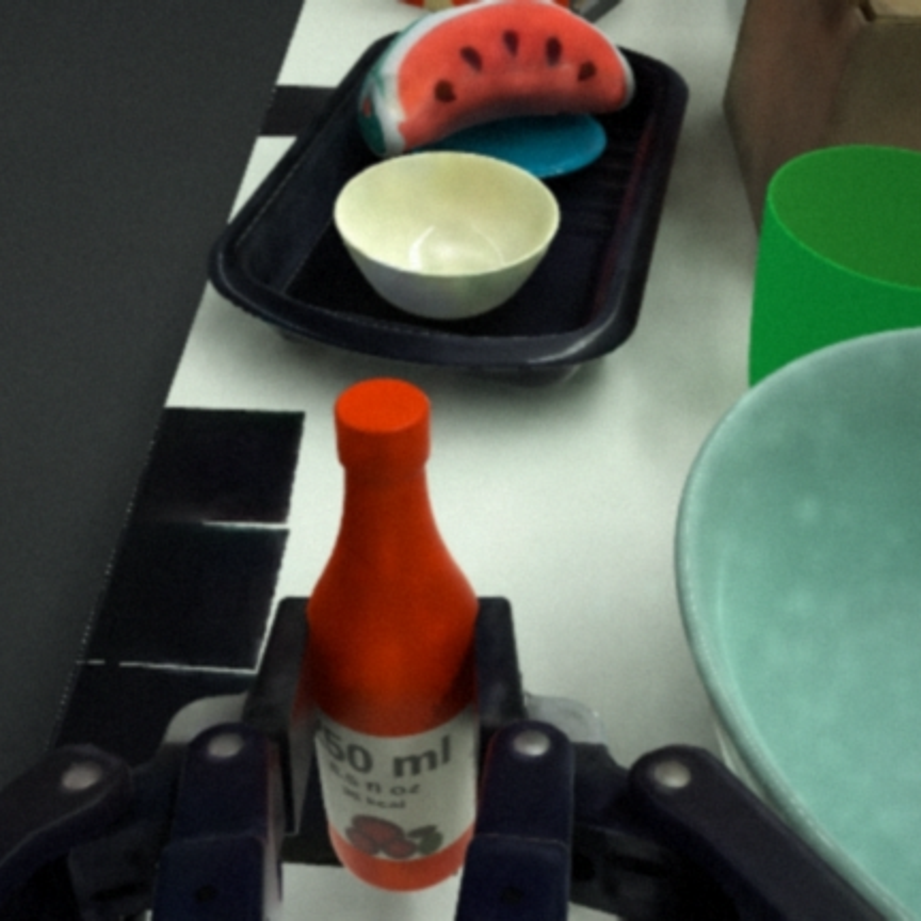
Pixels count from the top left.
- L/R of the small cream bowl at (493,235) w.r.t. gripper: right
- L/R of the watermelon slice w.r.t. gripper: right
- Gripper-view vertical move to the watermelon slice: up
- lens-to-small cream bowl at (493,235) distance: 39.7 cm
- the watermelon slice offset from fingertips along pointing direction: 29.5 cm
